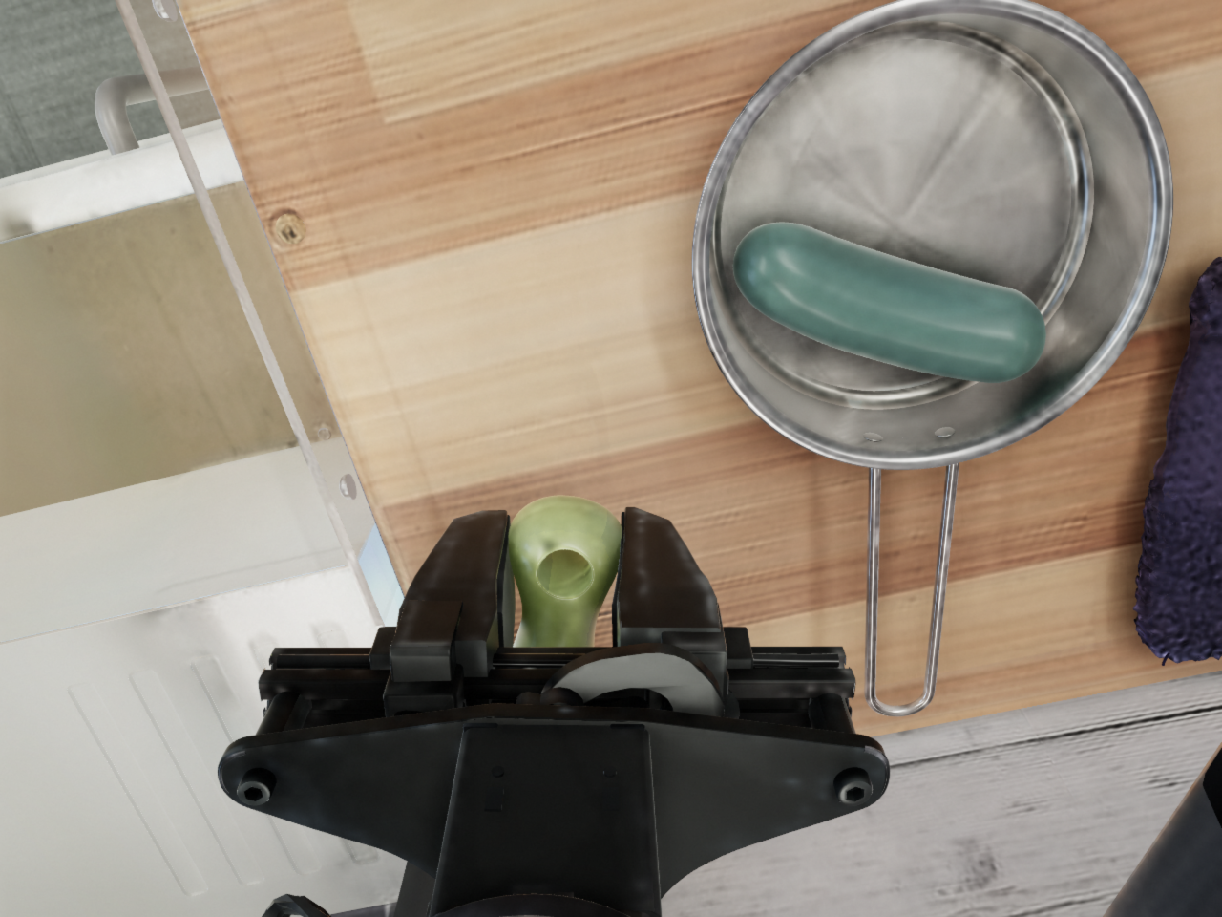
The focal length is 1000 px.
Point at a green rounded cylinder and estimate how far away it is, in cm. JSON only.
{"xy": [815, 291], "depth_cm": 21.4}
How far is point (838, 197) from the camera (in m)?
0.231
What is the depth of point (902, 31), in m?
0.216
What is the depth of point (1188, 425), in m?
0.243
